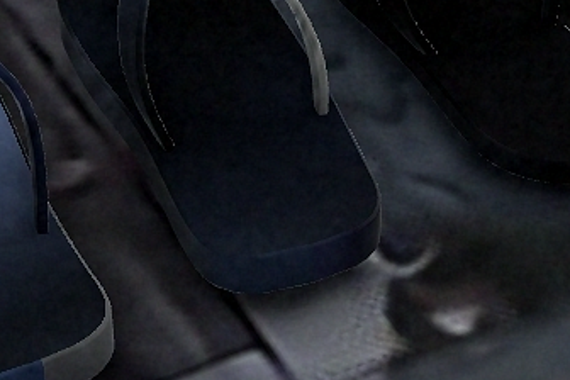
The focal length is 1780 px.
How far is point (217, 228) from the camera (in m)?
0.65
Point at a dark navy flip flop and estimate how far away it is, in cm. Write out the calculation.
Position in the image: (255, 190)
Opposite edges: (135, 156), (320, 45)
Apparent size = sqrt((320 - 135)^2 + (156 - 45)^2) = 216 px
True size: about 8.4 cm
Distance = focal length * true size / apparent size = 1780 * 8.4 / 216 = 69.2 cm
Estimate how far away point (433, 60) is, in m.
0.75
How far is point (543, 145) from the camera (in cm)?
70.5
